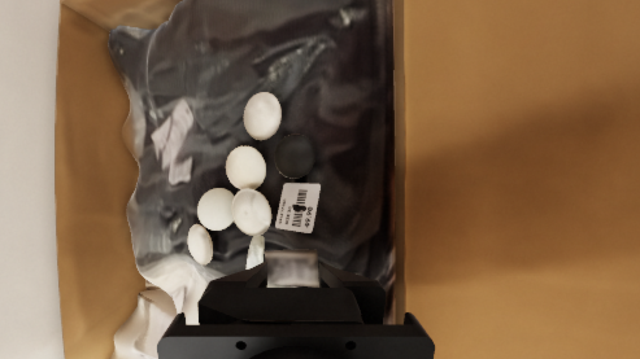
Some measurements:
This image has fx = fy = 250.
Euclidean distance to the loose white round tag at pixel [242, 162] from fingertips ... 11.2 centimetres
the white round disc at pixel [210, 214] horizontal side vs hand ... Left
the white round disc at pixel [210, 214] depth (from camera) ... 25.0 centimetres
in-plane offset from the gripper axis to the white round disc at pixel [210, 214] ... Left: 8.3 centimetres, up: 2.5 centimetres
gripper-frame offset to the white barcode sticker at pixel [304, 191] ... Right: 1.0 centimetres, up: 5.5 centimetres, forward: 3.7 centimetres
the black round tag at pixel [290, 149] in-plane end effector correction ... Left: 0.2 centimetres, up: 9.0 centimetres
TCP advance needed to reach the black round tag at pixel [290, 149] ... 4.8 centimetres
